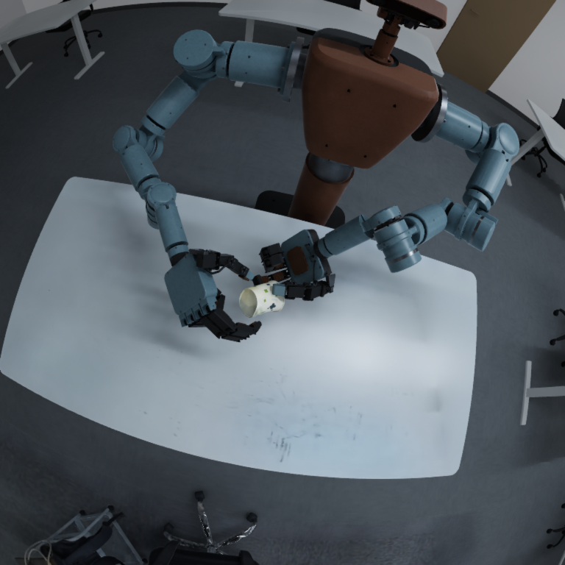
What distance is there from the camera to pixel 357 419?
2.483ft

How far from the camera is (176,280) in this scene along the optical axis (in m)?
0.529

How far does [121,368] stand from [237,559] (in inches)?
35.75

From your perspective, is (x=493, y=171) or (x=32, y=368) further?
(x=32, y=368)

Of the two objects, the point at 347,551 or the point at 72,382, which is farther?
the point at 347,551

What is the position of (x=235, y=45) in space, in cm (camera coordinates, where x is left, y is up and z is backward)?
(10.3, 51.4, -48.6)

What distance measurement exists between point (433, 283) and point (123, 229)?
3.415 ft

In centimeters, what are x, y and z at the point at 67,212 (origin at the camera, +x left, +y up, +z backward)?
(74.9, 24.2, -80.8)

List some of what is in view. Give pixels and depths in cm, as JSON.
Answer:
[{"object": "white cup", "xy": [253, 299], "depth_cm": 56.9}, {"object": "office chair", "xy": [188, 557], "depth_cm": 75.0}]

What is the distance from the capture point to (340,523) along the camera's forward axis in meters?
1.258

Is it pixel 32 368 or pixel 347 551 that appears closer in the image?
pixel 32 368

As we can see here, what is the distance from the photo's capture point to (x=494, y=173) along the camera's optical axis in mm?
517

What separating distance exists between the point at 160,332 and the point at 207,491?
1.077 metres

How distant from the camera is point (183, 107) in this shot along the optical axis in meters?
0.620

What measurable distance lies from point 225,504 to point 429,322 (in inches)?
53.33

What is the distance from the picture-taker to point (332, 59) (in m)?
0.436

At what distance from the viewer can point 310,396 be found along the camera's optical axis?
761mm

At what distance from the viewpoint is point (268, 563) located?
3.702 feet
